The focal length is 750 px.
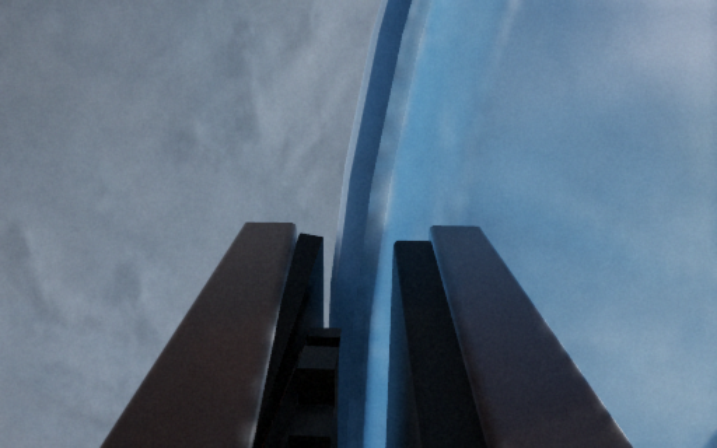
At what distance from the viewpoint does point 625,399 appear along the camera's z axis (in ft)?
0.420

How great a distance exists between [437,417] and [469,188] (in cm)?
5.2

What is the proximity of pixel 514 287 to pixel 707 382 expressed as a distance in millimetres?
121

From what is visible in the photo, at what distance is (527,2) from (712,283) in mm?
80

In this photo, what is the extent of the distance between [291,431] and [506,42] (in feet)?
0.198

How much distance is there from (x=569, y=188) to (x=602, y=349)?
3.2 centimetres

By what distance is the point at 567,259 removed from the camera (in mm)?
105

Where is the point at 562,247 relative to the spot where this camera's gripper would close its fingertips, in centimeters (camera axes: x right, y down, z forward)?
(2.8, -1.0, 3.8)

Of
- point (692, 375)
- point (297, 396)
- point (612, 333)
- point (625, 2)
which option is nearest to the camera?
point (297, 396)

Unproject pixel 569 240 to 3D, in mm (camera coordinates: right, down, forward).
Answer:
(29, 2, 104)

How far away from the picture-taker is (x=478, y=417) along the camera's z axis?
0.121 feet

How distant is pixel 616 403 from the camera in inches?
4.97

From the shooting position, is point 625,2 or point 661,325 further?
point 661,325

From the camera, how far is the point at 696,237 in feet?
0.426

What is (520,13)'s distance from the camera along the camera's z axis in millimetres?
85

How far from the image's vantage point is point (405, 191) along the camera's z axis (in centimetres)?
7.1

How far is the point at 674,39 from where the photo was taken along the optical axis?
10.8 centimetres

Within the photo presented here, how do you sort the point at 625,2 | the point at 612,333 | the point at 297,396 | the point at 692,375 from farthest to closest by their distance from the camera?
the point at 692,375 → the point at 612,333 → the point at 625,2 → the point at 297,396

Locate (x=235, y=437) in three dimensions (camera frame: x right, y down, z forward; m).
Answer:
(-0.006, 0.010, 0.034)

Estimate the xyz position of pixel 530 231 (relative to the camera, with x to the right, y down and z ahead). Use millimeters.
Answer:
(22, 1, 97)

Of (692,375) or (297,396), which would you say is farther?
(692,375)

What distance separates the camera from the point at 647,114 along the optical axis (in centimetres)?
10.9

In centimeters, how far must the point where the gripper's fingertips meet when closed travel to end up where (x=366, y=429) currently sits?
0.6

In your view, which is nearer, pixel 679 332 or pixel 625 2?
pixel 625 2

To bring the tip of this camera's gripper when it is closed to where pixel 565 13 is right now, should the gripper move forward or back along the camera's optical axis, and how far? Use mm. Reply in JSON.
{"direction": "forward", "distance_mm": 25}
